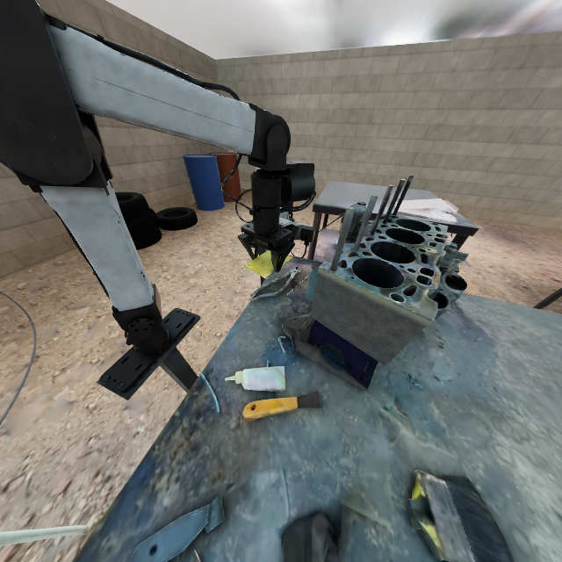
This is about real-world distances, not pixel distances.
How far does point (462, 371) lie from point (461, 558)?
0.298 m

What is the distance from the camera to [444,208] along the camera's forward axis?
1239 millimetres

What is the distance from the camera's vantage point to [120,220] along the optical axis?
0.241 meters

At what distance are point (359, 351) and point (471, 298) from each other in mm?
571

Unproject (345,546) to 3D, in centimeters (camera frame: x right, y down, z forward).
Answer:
(8.3, 34.2, 21.9)

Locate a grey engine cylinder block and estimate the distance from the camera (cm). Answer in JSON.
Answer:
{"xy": [389, 274], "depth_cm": 28.9}

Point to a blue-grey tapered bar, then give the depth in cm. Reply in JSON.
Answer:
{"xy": [165, 543], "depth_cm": 20.8}

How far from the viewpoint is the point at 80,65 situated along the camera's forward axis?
14.9 cm

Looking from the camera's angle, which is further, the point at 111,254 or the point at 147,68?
the point at 111,254

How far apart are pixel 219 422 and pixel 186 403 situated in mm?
77

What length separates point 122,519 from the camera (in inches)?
9.01

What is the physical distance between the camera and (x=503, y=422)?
320mm

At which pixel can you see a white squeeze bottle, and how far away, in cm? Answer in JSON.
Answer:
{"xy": [266, 379], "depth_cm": 35.1}

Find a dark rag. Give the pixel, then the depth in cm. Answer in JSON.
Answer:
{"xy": [307, 543], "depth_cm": 21.1}

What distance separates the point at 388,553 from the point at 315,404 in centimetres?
17.1

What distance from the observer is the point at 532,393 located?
0.359 m

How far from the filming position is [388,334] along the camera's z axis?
0.249m

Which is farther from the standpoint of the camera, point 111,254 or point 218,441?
point 218,441

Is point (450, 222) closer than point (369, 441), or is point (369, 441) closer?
point (369, 441)

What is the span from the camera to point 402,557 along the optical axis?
0.703ft

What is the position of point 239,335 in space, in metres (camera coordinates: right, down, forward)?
(-0.108, 0.143, 0.441)
